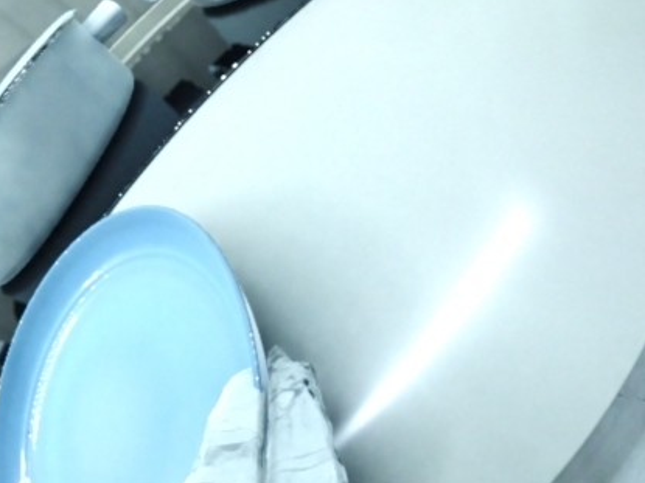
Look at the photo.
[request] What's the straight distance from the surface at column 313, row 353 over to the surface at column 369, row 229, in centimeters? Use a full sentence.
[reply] The 3D distance between the surface at column 313, row 353 and the surface at column 369, row 229 comes to 4.7 cm.
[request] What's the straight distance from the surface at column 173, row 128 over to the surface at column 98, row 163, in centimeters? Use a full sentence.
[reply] The 3D distance between the surface at column 173, row 128 and the surface at column 98, row 163 comes to 10.7 cm.
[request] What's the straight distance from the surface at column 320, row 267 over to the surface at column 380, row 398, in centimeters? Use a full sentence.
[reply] The 3D distance between the surface at column 320, row 267 and the surface at column 380, row 398 comes to 5.1 cm.
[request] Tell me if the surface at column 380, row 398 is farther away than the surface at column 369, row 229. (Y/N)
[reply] N.
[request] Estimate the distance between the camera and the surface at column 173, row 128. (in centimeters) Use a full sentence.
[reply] The surface at column 173, row 128 lies at roughly 24.1 cm from the camera.
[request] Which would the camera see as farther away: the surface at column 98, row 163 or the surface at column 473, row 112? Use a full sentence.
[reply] Between the surface at column 98, row 163 and the surface at column 473, row 112, the more distant from the lens is the surface at column 98, row 163.
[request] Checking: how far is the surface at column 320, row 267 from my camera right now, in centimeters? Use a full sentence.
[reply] The distance between the lens and the surface at column 320, row 267 is 13.3 cm.
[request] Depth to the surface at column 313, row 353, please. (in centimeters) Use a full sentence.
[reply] In this image, the depth of the surface at column 313, row 353 is roughly 11.7 cm.
